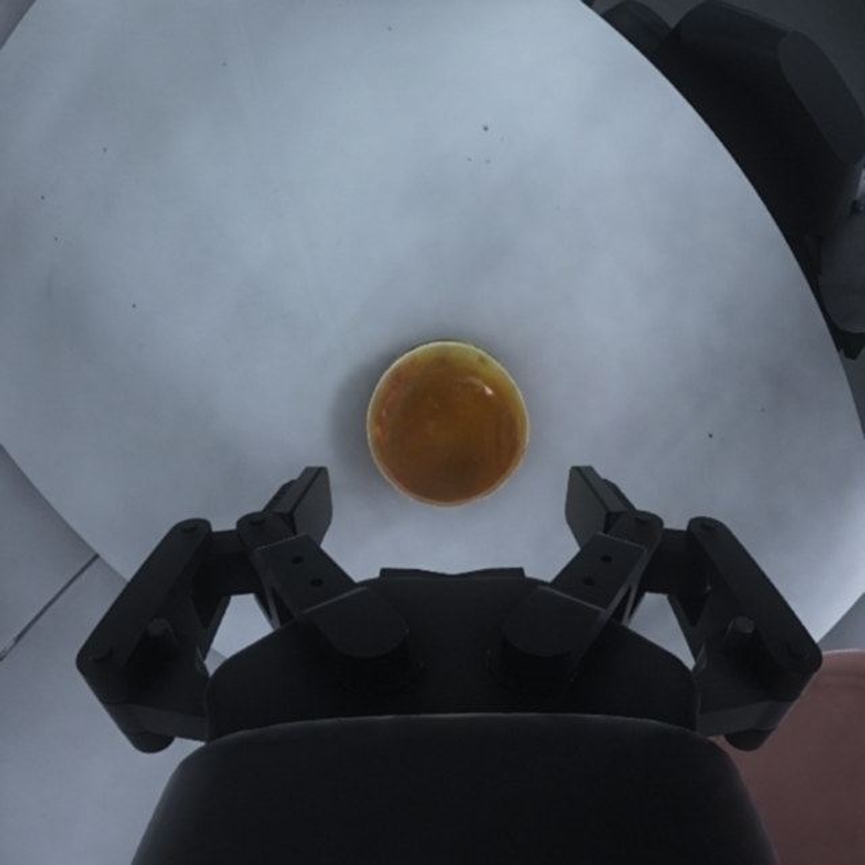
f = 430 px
To reach the spot at pixel 81,350, the hand has to go left.
In the gripper's forward direction, the gap from the tips to the spot at pixel 81,350 measures 10.2 cm.
The approach depth from the fingertips to the spot at pixel 183,166 is about 10.3 cm.
The gripper's remaining advance to be level with the spot at pixel 429,37 is 10.7 cm.
Measured against the claw, the spot at pixel 183,166 lies left.
With the gripper as reference, the spot at pixel 429,37 sits to the left.
